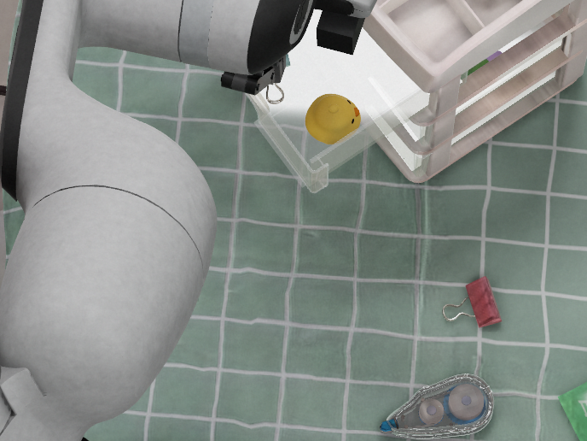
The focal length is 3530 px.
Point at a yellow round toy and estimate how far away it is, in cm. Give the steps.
Position in the image: (329, 125)
Edges: (308, 132), (353, 102)
Size in pixels = sqrt((353 - 308)^2 + (132 - 102)^2) = 54 px
Actual size ≈ 3.9 cm
Depth = focal length * actual size / size in pixels = 3530 * 3.9 / 54 = 254.9 cm
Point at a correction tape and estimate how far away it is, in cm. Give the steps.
Position in the image: (470, 403)
Edges: (392, 412), (493, 401)
Size in pixels = sqrt((493 - 392)^2 + (412 - 401)^2) = 102 px
Actual size ≈ 7.5 cm
Depth = focal length * actual size / size in pixels = 3530 * 7.5 / 102 = 259.6 cm
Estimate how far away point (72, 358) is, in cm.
193.9
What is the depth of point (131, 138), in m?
2.041
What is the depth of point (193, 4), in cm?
218.7
